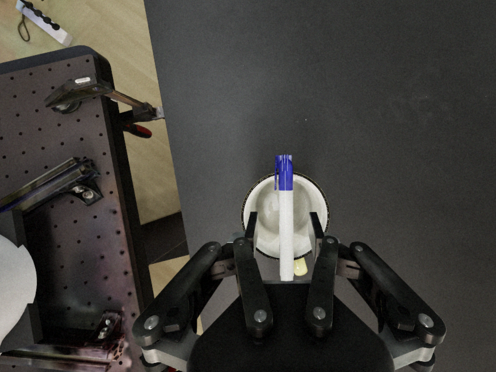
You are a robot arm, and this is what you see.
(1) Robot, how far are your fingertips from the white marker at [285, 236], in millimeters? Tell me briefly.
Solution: From the end effector fingertips to the white marker at [285, 236] it is 25 millimeters.
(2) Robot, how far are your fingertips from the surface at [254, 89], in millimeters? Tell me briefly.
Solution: From the end effector fingertips to the surface at [254, 89] it is 216 millimeters.
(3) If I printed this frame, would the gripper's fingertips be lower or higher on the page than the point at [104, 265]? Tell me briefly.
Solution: The gripper's fingertips are higher in the frame.
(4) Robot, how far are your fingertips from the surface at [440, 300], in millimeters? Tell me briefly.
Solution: From the end effector fingertips to the surface at [440, 300] it is 298 millimeters.
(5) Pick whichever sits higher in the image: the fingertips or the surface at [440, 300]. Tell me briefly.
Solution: In the image, the fingertips appear higher than the surface at [440, 300].
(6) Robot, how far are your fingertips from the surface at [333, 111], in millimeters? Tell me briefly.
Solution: From the end effector fingertips to the surface at [333, 111] it is 201 millimeters.
